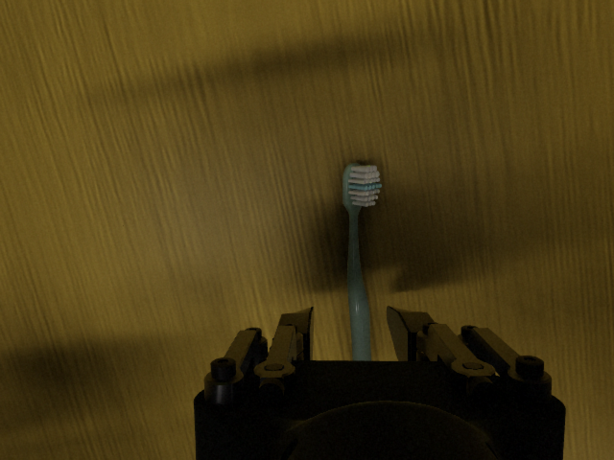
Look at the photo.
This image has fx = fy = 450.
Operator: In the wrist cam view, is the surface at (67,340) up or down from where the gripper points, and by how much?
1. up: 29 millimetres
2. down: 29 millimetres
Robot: 2. down: 29 millimetres
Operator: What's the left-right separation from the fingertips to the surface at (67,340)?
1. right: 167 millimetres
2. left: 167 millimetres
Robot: 2. left: 167 millimetres
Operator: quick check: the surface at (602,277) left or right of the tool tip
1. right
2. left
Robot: 1. right
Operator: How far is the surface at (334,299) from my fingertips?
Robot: 30 millimetres
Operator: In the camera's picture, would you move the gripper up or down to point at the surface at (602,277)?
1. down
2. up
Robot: 2. up
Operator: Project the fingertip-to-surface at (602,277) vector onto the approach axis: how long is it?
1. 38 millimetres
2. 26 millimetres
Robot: 2. 26 millimetres
